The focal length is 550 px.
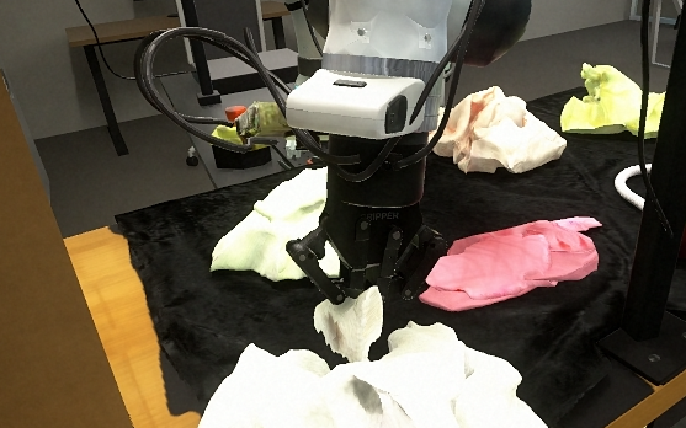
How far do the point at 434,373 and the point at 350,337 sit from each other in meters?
0.103

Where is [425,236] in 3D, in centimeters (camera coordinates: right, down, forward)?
(6.7, 1.9, 44.0)

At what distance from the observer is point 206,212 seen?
75.0cm

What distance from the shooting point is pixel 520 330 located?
18.67 inches

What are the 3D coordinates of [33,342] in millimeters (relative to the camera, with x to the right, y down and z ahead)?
(-145, 61, 263)

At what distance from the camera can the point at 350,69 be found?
35.9cm

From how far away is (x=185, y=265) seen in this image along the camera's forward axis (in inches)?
24.45

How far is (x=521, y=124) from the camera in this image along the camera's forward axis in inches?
31.44

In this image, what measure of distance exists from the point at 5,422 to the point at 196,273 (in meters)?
0.340

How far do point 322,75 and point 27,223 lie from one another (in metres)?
0.197

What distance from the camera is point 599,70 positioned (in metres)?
0.856

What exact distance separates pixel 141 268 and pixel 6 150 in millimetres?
413

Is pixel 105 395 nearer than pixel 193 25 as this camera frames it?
Yes

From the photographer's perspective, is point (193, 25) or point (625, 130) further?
point (193, 25)

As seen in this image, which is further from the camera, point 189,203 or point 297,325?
point 189,203

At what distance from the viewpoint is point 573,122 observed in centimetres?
88.0

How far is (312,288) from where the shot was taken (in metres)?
0.570
